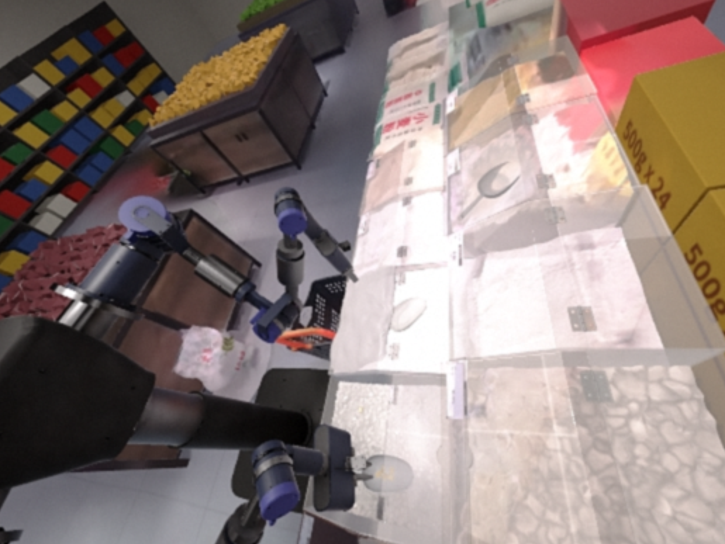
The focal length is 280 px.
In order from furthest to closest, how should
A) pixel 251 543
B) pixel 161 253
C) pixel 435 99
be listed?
pixel 435 99, pixel 161 253, pixel 251 543

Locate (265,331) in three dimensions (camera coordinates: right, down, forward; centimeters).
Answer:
(-26.2, 16.4, 76.6)

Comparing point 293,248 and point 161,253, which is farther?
point 161,253

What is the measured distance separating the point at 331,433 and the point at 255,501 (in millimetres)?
194

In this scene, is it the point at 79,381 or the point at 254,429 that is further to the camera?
the point at 254,429

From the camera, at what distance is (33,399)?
529 millimetres

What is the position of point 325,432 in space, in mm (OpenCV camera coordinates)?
(-84, 372, 631)

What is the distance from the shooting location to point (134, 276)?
70.8 cm

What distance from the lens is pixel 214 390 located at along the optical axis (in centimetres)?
188.1

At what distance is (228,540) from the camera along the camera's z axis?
1.553ft

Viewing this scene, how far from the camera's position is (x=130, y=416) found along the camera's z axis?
0.657 meters

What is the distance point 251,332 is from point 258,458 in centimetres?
192.4

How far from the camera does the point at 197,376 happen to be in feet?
5.998

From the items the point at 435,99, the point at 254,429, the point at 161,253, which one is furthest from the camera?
the point at 435,99

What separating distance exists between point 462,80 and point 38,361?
166.6cm

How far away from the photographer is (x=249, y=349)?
216.0cm

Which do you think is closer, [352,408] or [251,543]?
[251,543]

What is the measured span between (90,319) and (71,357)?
10.2 cm

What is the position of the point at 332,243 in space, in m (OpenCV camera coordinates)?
(-0.076, -0.069, 0.740)

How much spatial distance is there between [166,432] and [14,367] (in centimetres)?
36.4

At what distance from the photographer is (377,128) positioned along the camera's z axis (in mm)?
1479

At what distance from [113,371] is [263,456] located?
41.9cm

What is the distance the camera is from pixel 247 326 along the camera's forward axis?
2335mm
